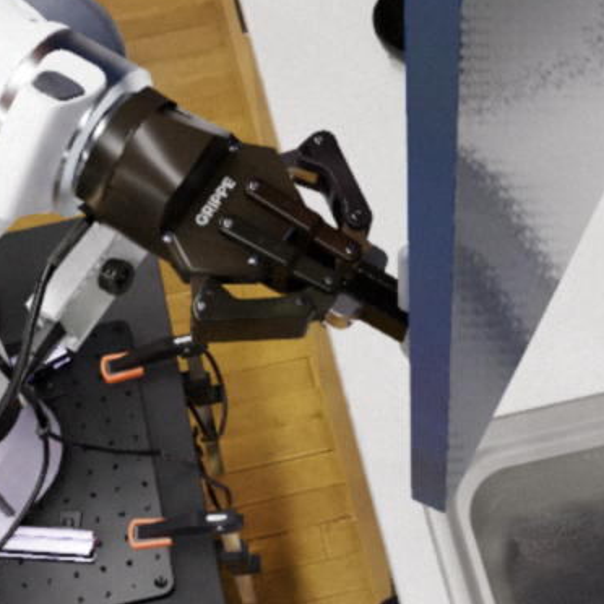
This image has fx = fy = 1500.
Estimate depth: point column 185, row 393. Tell me briefly. The camera is 5.2 feet from point column 185, row 393.
which one closer to camera, point column 411, row 512 or point column 513, row 367? Tell me briefly. Looks like point column 513, row 367.
Determine whether point column 94, row 90 is positioned at a distance of less than 2 feet from the camera. No
how about point column 122, row 349, is it farther than 9 feet from the camera No
Could you estimate how far point column 254, row 247 is from the camera? Tell me briefly. I'd say 2.4 feet.
